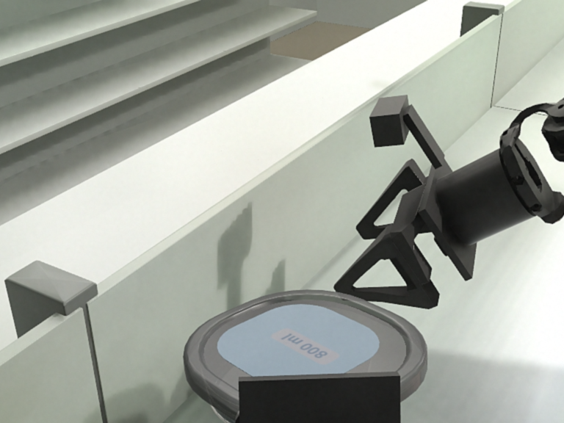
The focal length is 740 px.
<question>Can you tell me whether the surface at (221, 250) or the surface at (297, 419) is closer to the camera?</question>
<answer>the surface at (297, 419)</answer>
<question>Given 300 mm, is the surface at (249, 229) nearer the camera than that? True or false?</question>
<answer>false</answer>
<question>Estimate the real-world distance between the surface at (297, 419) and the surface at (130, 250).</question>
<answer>approximately 565 mm</answer>
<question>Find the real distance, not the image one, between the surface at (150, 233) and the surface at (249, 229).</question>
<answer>approximately 256 mm</answer>
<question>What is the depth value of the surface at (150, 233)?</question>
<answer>approximately 865 mm</answer>
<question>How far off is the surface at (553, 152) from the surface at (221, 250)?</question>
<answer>approximately 268 mm</answer>
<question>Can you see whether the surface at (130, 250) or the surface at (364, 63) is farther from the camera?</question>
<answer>the surface at (364, 63)</answer>
